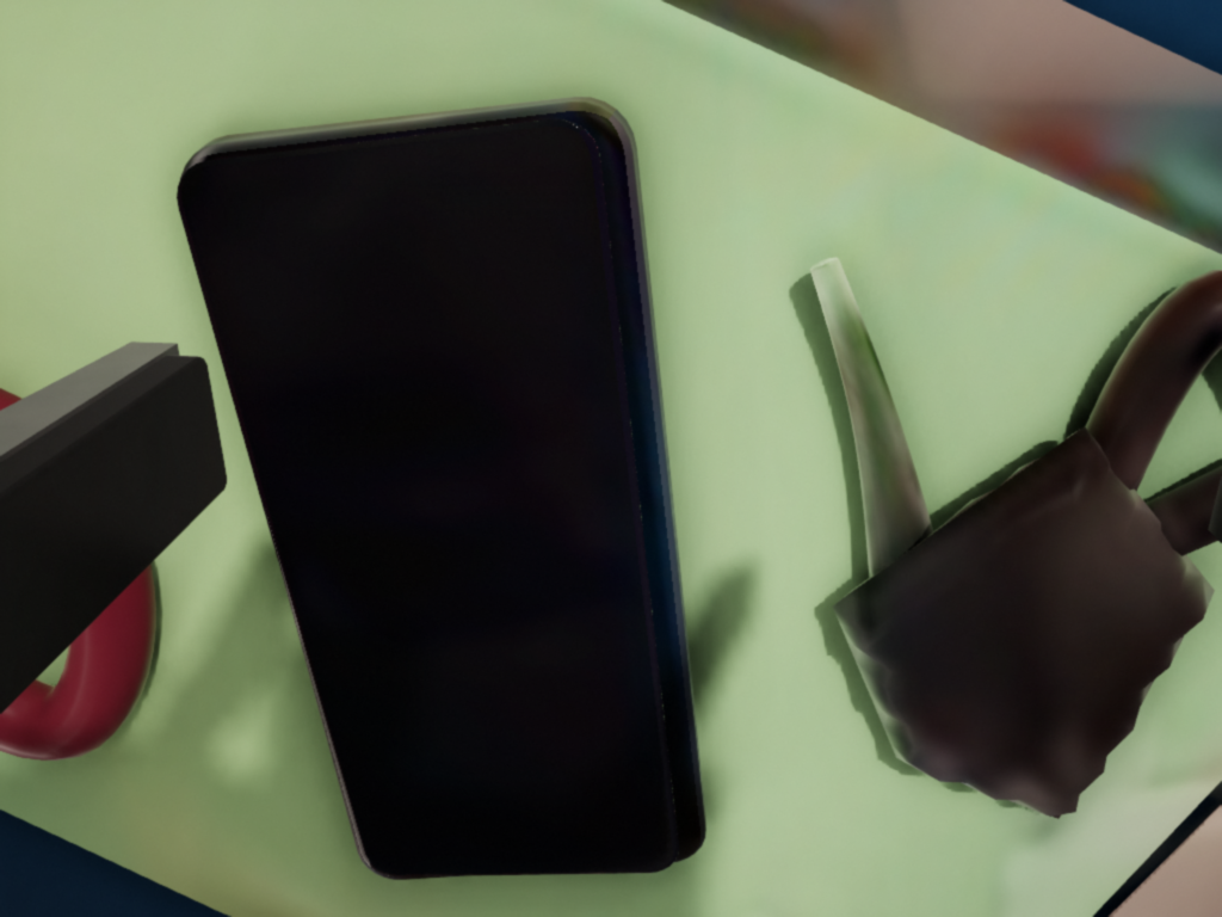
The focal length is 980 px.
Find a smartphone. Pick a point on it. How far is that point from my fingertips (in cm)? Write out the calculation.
Where the fingertips would meet: pixel (701, 439), depth ≈ 8.2 cm
Smartphone: pixel (413, 355), depth ≈ 17.1 cm
Forward = object depth - fingertip depth = 17.1 - 8.2 = 8.9 cm
Right of the fingertips ≈ -4.2 cm
Down from the fingertips ≈ -1.6 cm
Distance = sqrt(forward^2 + right^2 + down^2) = sqrt(8.9^2 + (-4.2)^2 + (-1.6)^2) = 10.0 cm
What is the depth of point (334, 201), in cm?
16.1
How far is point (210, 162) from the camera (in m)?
0.16
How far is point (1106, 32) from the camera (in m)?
0.15
